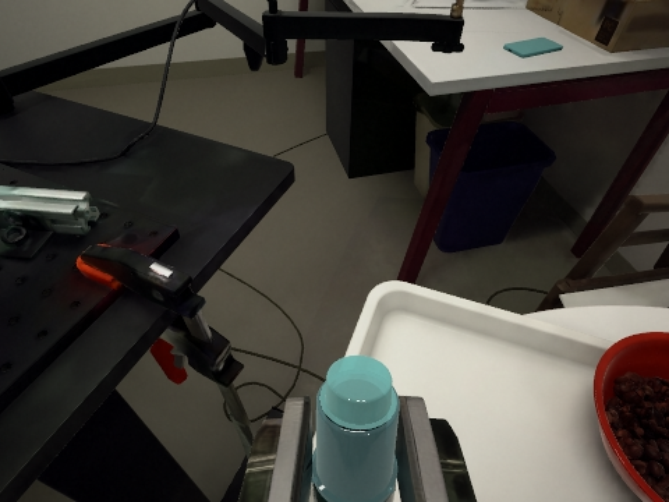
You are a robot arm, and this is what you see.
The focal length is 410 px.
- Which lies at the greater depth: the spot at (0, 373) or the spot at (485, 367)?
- The spot at (485, 367)
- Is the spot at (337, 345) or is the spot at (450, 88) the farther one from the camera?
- The spot at (337, 345)
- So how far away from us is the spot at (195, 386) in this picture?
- ~113.9 centimetres
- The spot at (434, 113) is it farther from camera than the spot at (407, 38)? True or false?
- True
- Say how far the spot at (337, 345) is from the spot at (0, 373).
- ~102.6 centimetres
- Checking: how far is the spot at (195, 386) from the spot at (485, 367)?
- ~95.7 centimetres
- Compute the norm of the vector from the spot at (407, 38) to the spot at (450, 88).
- ~41.4 centimetres
